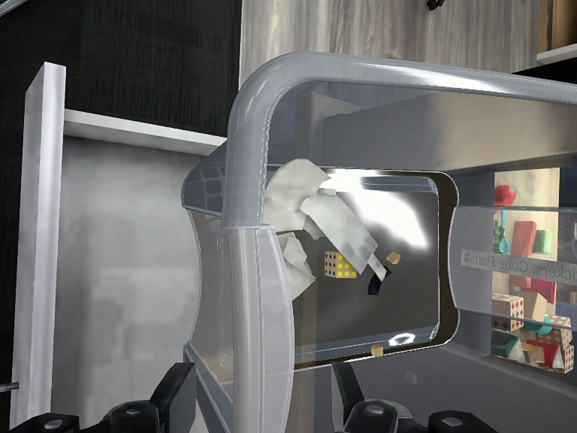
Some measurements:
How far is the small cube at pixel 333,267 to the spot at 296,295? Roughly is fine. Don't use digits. five centimetres
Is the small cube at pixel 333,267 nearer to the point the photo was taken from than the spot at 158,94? yes
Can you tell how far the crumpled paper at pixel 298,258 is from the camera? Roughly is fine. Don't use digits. fifty centimetres
